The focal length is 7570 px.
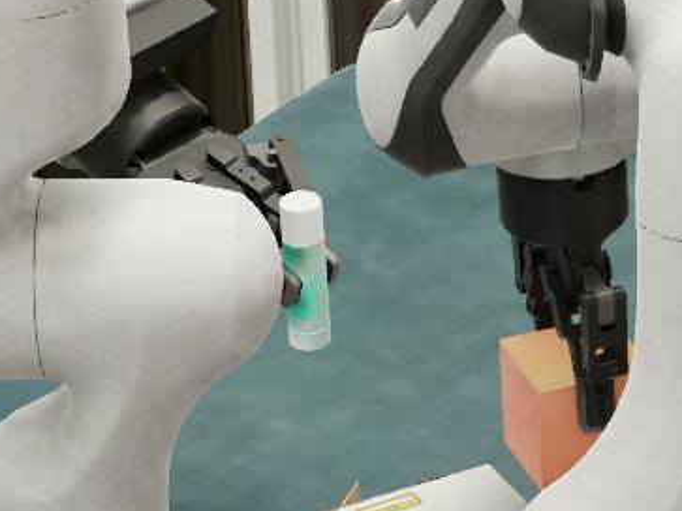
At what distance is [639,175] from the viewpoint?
377.1 centimetres

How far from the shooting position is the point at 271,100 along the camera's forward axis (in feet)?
17.27

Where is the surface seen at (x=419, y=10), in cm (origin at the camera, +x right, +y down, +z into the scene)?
(4.3, -13.3, 410.5)

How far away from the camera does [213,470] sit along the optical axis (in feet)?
15.22

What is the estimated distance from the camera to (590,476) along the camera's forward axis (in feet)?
12.52

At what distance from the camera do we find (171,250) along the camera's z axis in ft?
13.43

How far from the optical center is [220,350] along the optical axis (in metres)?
4.11

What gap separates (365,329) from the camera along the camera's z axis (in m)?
4.78

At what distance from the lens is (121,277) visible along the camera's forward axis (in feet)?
13.42

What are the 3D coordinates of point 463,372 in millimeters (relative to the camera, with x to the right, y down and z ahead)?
(76, 73, 4723)

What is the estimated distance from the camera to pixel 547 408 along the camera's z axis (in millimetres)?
4374
